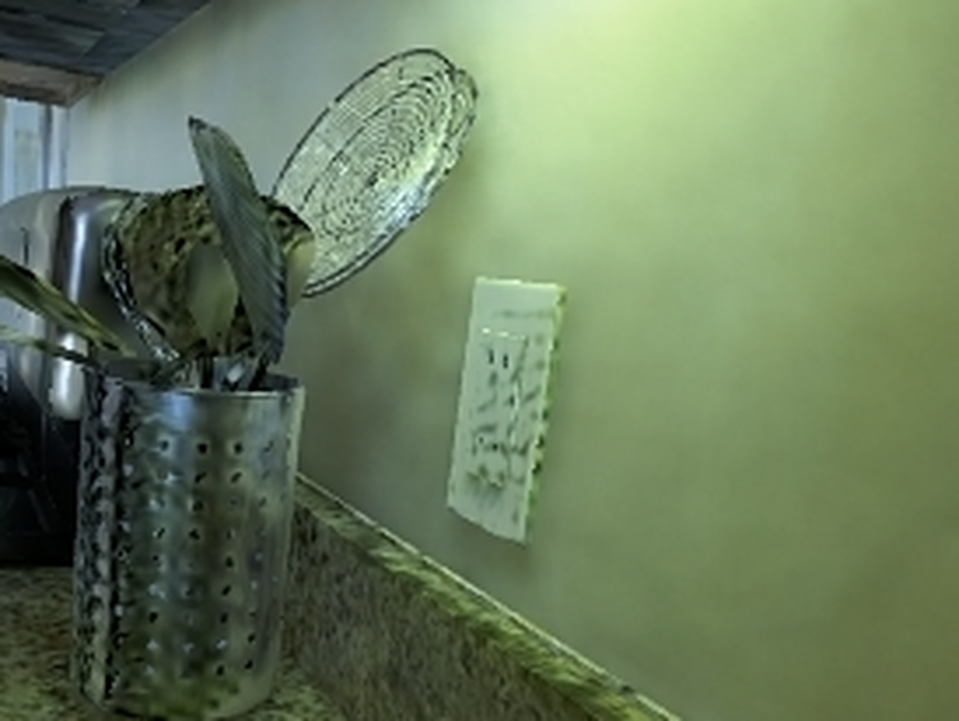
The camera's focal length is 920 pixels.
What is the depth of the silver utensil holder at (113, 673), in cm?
48.5
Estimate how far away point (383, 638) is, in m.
0.474
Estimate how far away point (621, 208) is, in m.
0.359
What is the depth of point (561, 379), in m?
0.391
